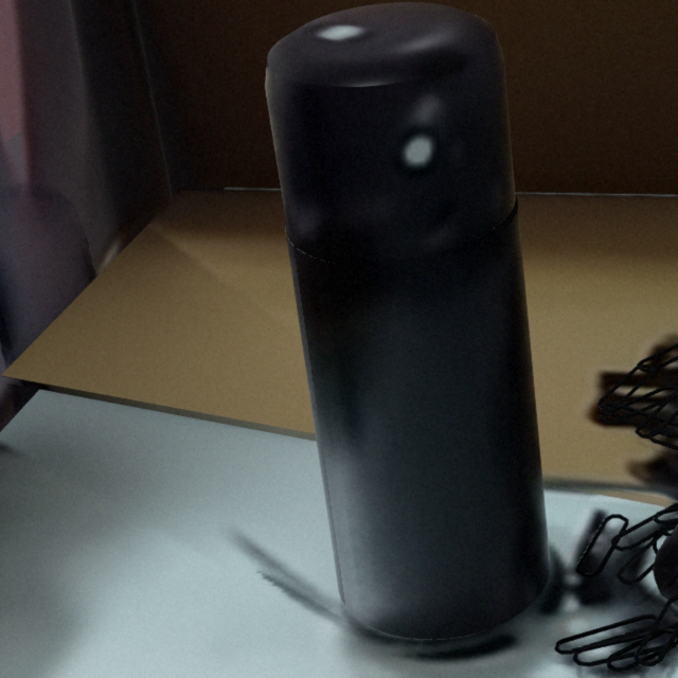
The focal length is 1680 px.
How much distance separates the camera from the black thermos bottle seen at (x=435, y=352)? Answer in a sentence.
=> The z-distance from the camera to the black thermos bottle seen at (x=435, y=352) is 41.1 centimetres.
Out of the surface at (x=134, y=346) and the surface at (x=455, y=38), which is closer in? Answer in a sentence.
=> For the surface at (x=134, y=346) versus the surface at (x=455, y=38), closer to the camera is the surface at (x=455, y=38).
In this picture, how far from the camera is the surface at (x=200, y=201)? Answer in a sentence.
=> The estimated depth of the surface at (x=200, y=201) from the camera is 72.0 centimetres.
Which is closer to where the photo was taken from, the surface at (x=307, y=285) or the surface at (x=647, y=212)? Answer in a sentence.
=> Comparing how far the surface at (x=307, y=285) and the surface at (x=647, y=212) are from the camera, the nearer is the surface at (x=307, y=285).
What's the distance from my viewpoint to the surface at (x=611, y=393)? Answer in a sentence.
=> Relative to the camera, the surface at (x=611, y=393) sits at a depth of 54.4 centimetres.
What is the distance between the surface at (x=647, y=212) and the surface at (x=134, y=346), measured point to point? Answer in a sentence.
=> Measured point to point, the surface at (x=647, y=212) and the surface at (x=134, y=346) are 20.7 centimetres apart.
